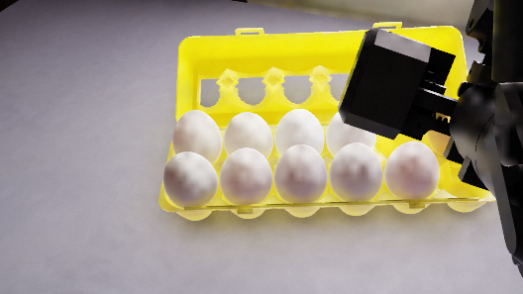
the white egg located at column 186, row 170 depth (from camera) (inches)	17
